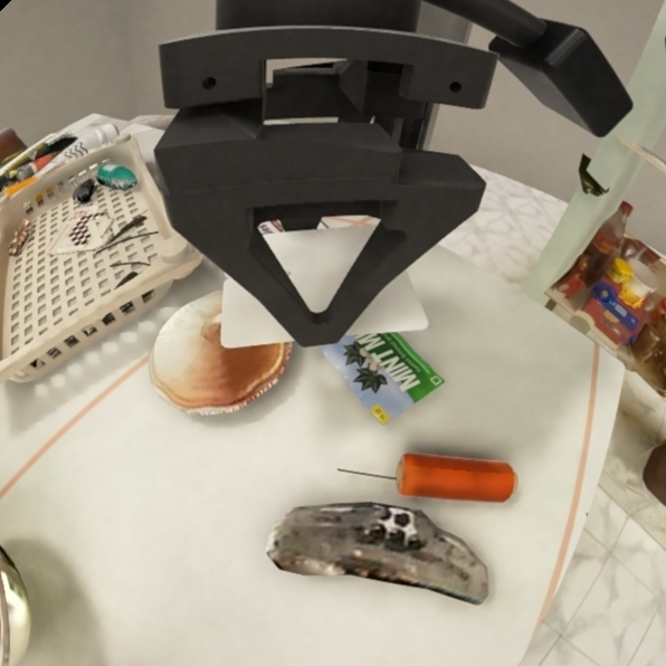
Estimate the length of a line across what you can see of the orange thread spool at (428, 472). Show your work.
Actual size ~ 2.0 cm
Edge pixels: (426, 498), (430, 454)
Apparent size = sqrt((430 - 426)**2 + (498 - 454)**2) = 44 px
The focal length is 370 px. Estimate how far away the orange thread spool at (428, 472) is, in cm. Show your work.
Distance = focal length * actual size / apparent size = 370 * 2.0 / 44 = 16.8 cm
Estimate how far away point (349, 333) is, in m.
0.133
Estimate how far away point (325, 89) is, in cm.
11.4
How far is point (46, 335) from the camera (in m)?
0.136
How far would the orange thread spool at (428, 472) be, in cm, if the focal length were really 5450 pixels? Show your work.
Distance = focal length * actual size / apparent size = 5450 * 2.0 / 44 = 247.7 cm
